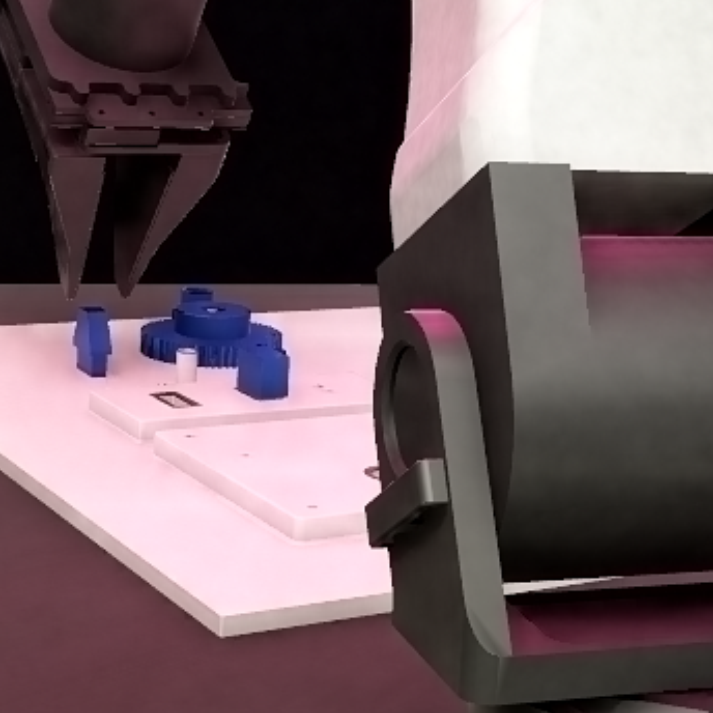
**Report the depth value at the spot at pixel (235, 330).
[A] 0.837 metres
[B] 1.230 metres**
A

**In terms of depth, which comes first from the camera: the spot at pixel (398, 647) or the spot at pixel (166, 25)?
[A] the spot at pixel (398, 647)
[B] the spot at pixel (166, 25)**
A

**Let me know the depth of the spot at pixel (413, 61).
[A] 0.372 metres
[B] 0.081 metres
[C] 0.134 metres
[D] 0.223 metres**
A

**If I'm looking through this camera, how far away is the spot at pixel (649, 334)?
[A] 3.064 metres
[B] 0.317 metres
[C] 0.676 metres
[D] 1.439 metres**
B

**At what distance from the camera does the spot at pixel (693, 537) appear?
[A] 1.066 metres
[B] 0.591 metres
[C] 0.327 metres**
C

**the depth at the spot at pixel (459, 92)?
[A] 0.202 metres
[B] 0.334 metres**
B

